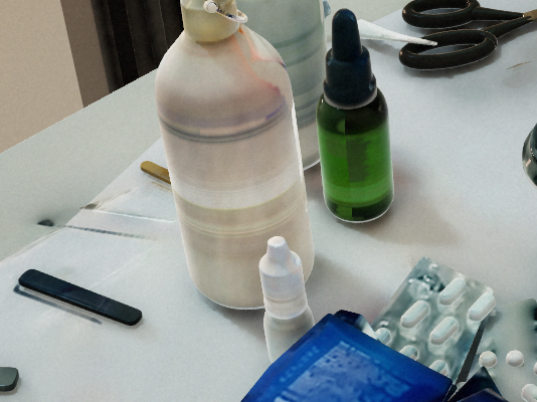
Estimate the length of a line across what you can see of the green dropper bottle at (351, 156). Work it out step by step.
Actual size: about 3.5 cm
Edge pixels: (320, 159), (391, 153)
Size in the image = sqrt((391 - 320)^2 + (159 - 153)^2) = 71 px
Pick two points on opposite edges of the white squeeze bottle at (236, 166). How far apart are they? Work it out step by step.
Actual size: about 6.1 cm
Edge pixels: (170, 176), (301, 158)
Size in the image = sqrt((301 - 170)^2 + (176 - 158)^2) = 132 px
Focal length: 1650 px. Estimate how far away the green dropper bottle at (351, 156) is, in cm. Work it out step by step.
Distance = focal length * actual size / size in the image = 1650 * 3.5 / 71 = 81.3 cm
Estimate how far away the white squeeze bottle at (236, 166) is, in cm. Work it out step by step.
Distance = focal length * actual size / size in the image = 1650 * 6.1 / 132 = 76.2 cm
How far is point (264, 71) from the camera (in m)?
0.72
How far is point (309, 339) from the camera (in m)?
0.72
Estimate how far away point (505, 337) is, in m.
0.74
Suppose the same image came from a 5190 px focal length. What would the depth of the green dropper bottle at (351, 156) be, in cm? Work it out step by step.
Distance = focal length * actual size / size in the image = 5190 * 3.5 / 71 = 255.8 cm
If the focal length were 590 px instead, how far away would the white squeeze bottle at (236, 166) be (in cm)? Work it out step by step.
Distance = focal length * actual size / size in the image = 590 * 6.1 / 132 = 27.3 cm
